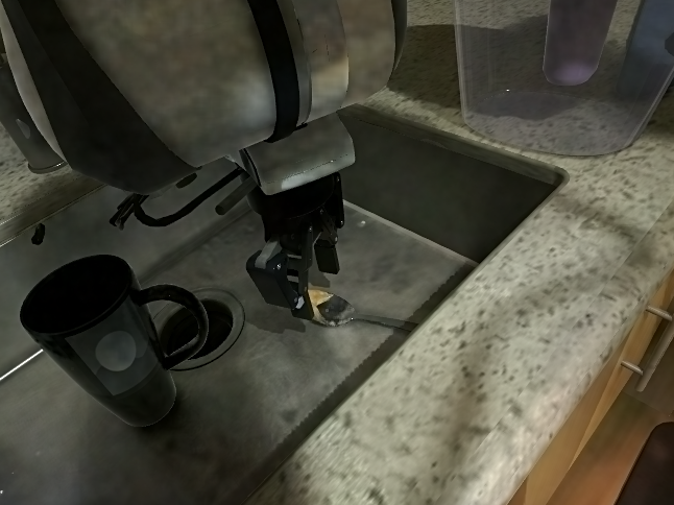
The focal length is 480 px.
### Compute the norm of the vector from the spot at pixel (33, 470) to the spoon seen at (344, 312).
13.2 inches.

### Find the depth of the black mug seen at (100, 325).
13.9 inches.

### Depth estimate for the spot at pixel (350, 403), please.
10.9 inches.

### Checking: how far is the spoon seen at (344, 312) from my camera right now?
20.6 inches.

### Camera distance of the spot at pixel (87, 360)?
14.4 inches.

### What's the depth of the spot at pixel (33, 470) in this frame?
17.4 inches.

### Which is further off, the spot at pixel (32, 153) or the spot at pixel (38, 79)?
The spot at pixel (32, 153).

